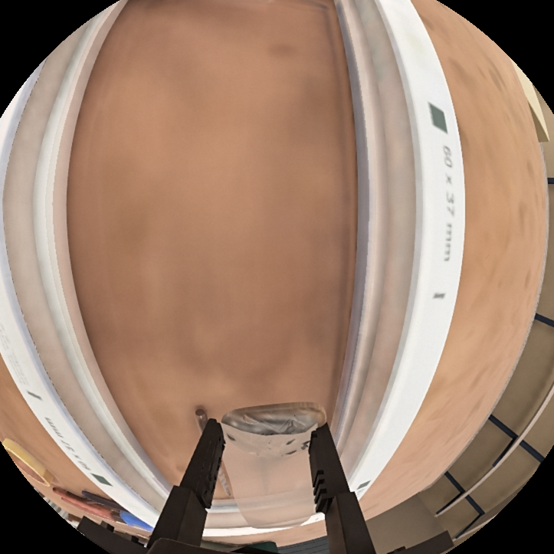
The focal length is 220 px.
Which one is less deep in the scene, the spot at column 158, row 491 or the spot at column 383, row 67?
spot at column 383, row 67

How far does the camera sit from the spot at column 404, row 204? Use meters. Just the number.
0.082

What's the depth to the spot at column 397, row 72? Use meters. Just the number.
0.062

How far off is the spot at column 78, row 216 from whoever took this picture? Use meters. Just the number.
0.077

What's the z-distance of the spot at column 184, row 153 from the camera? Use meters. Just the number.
0.084

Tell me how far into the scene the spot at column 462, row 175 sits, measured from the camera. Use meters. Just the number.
0.071

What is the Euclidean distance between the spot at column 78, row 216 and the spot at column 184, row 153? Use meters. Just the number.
0.063

